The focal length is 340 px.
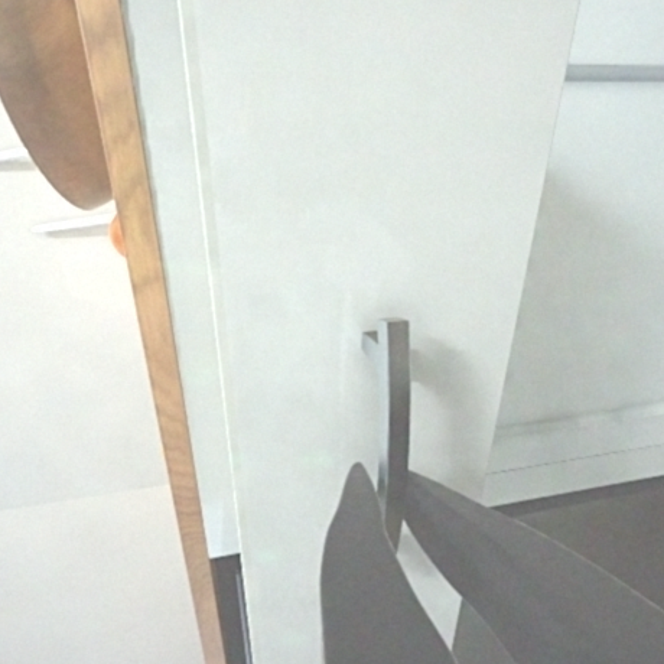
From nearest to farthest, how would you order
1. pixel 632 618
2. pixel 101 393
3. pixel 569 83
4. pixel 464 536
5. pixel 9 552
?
pixel 632 618, pixel 464 536, pixel 569 83, pixel 101 393, pixel 9 552

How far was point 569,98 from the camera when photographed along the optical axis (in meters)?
0.305

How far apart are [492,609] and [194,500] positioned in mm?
340

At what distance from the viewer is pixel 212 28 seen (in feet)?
0.267

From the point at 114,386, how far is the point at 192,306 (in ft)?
3.060

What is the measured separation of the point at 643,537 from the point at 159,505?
1.298 meters

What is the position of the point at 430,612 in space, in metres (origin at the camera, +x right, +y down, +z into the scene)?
(0.052, 0.161, 0.226)

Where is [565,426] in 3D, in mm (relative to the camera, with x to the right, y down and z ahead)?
(270, 107, 467)

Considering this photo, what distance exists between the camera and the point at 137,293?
0.832ft

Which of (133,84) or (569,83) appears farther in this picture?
(569,83)

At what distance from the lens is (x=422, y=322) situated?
0.463ft

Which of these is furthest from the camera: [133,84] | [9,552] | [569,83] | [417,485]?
[9,552]

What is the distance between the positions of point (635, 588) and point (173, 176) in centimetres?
91.1

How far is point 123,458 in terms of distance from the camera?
1.102 meters

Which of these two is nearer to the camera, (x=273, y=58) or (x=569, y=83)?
(x=273, y=58)

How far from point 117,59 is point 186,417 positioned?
0.947ft

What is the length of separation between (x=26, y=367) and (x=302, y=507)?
114.5cm

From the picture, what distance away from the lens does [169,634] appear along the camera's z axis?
1516mm

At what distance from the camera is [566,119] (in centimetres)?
31.2

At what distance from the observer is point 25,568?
1.169 m

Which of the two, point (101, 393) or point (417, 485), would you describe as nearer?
point (417, 485)

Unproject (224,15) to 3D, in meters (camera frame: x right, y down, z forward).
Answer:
(-0.030, -0.087, 0.081)

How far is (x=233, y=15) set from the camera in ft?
0.268
